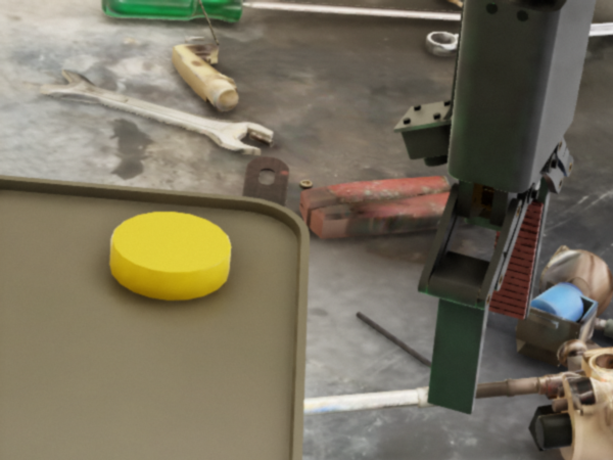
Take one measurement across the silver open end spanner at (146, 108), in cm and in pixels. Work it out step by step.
Physical size ≈ 14.4 cm
Opposite edges: (58, 84), (242, 136)
Size in pixels = √((242 - 58)² + (136 - 84)²) = 191 px
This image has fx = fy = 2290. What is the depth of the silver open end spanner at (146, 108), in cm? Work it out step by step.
Distance = focal length · physical size / size in pixels = 2290 · 14.4 / 191 = 172.6 cm
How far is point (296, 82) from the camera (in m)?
1.703
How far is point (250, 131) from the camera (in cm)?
162.7
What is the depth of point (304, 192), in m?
1.535
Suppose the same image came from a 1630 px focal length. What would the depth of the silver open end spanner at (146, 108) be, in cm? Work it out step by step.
Distance = focal length · physical size / size in pixels = 1630 · 14.4 / 191 = 122.9 cm
